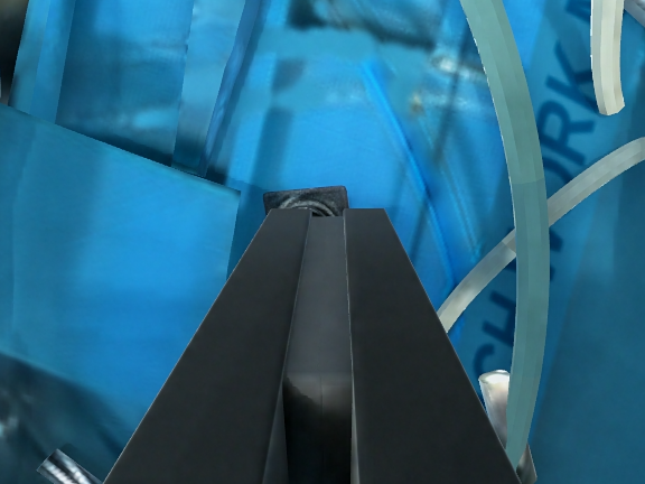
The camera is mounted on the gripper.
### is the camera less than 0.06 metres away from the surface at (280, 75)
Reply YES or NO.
NO

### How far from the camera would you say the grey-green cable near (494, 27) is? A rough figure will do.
around 0.06 metres

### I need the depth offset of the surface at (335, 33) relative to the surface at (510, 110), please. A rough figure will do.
around 0.02 metres

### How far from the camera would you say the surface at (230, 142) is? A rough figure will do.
around 0.08 metres

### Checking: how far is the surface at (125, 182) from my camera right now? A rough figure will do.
around 0.07 metres

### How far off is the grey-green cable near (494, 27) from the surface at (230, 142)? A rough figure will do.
around 0.05 metres

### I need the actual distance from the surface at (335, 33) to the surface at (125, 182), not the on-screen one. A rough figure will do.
around 0.05 metres

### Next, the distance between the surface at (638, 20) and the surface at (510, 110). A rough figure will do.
around 0.05 metres

